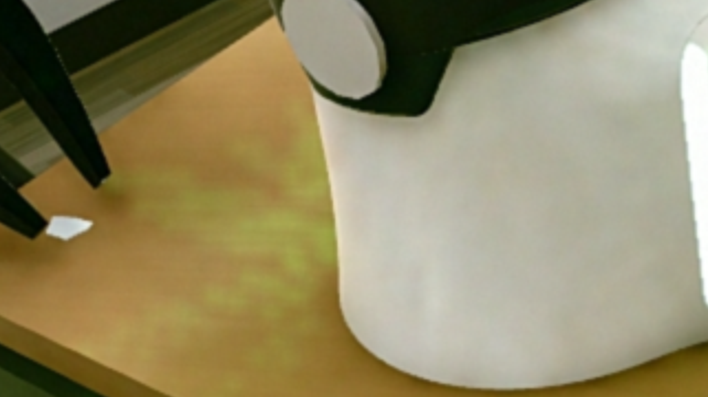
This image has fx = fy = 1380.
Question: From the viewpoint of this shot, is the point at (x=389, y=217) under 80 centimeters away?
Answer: Yes.

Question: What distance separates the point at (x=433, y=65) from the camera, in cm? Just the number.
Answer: 35.0

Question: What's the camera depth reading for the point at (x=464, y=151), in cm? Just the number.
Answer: 36.5

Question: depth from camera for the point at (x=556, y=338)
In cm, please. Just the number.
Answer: 38.4

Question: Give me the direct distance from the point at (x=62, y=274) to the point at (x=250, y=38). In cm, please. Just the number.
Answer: 17.9

